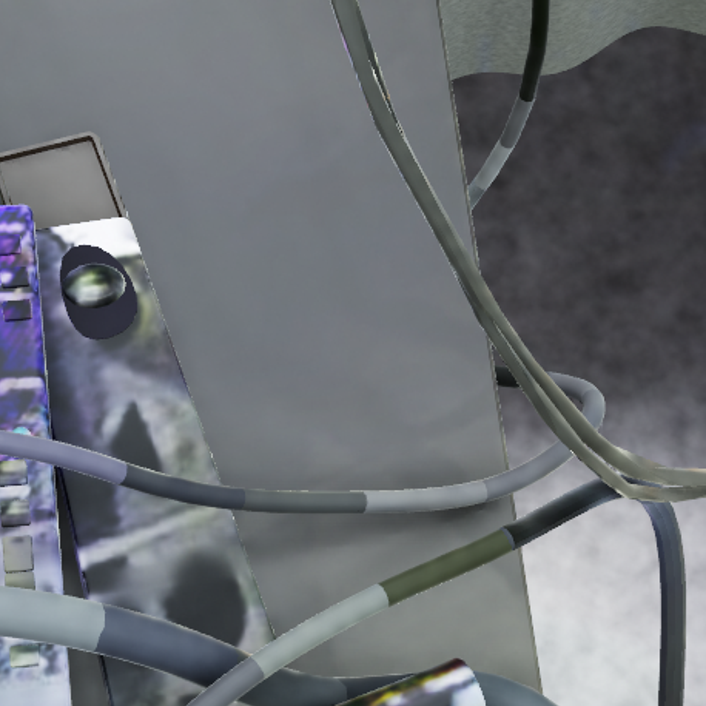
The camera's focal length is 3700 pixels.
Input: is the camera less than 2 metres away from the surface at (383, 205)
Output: yes
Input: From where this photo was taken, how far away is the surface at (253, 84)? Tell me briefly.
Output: I'd say 1.075 metres.
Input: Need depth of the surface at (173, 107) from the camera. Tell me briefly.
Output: I'd say 1.071 metres.
